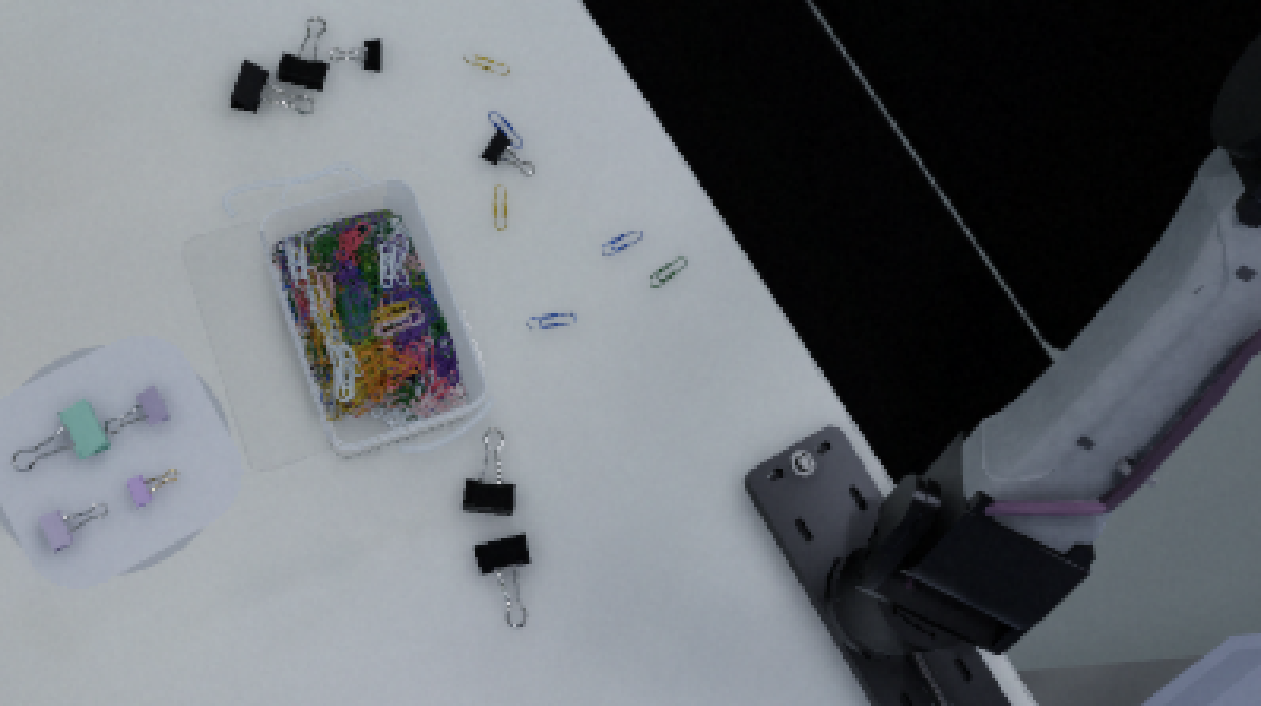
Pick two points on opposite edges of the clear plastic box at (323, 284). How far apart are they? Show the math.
Physical span ≈ 16.5 cm
Edges: (287, 177), (377, 446)
Span in pixels = sqrt((377 - 287)^2 + (446 - 177)^2) = 284 px
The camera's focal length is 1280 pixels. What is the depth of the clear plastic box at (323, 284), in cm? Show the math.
Depth = focal length * physical span / span in pixels = 1280 * 16.5 / 284 = 74.4 cm
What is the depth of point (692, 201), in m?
0.816
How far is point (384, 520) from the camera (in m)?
0.714
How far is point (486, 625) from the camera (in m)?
0.705
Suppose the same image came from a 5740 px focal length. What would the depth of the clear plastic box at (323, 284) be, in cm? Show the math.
Depth = focal length * physical span / span in pixels = 5740 * 16.5 / 284 = 333.5 cm
